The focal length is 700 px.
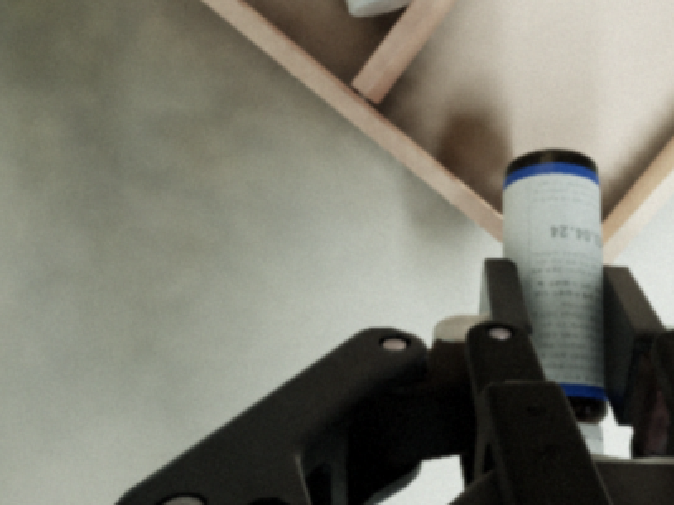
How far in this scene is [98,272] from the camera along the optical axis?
0.263 metres

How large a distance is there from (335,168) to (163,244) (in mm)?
67

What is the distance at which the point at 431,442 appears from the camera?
0.120 m

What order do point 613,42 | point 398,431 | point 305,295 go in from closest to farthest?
point 398,431 → point 613,42 → point 305,295

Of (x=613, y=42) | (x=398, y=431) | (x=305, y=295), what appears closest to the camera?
(x=398, y=431)

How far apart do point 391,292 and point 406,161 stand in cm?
5.4

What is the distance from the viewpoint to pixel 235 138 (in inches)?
9.73

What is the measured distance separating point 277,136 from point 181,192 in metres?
0.039

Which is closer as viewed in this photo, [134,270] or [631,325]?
[631,325]

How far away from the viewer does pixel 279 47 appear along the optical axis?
0.696 ft

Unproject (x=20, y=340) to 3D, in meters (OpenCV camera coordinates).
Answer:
(-0.113, 0.033, 0.272)

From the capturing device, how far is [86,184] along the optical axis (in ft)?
0.847

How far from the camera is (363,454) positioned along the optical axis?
0.415ft

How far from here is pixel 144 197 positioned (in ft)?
0.838

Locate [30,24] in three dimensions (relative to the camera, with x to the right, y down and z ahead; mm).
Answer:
(-98, -74, 253)

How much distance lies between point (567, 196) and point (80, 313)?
0.604 ft

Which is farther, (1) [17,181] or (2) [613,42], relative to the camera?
(1) [17,181]

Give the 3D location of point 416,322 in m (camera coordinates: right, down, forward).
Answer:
(0.029, 0.025, 0.246)

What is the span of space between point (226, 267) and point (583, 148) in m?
0.130

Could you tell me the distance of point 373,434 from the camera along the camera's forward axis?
0.121 meters

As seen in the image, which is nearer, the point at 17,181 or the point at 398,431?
the point at 398,431

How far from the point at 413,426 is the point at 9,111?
20.1 centimetres

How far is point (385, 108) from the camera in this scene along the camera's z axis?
0.235 metres
